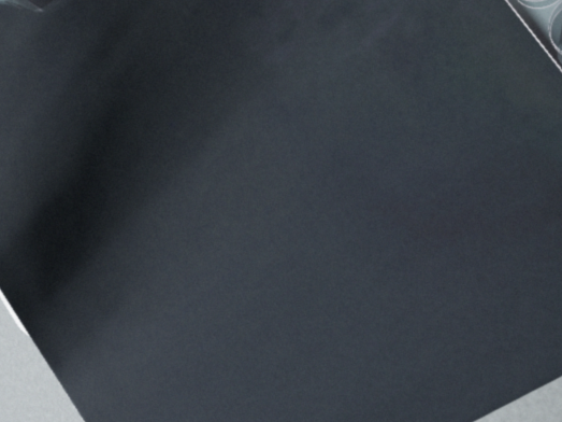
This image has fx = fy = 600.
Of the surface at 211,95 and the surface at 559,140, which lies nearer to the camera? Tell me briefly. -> It looks like the surface at 559,140 is nearer.
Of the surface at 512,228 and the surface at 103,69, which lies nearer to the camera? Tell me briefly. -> It looks like the surface at 512,228 is nearer.
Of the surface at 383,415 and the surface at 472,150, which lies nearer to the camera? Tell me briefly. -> It looks like the surface at 472,150 is nearer.
